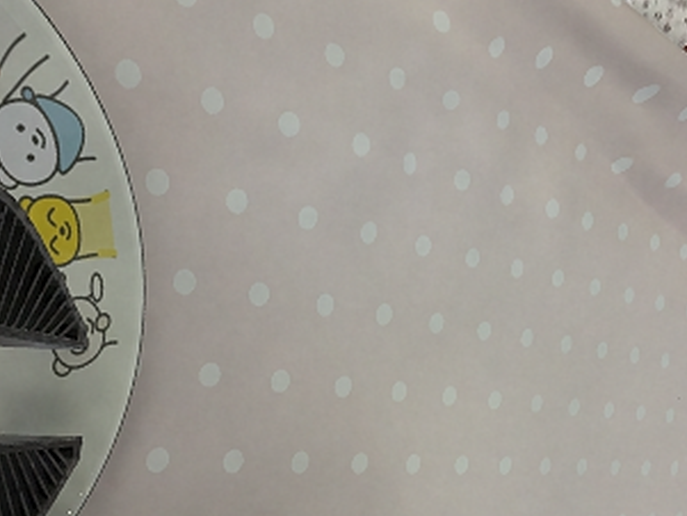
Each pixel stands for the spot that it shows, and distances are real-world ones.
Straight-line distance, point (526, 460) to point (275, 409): 6.1 in.
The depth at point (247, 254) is 13.6 in.
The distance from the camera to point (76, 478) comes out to 10.5 in.
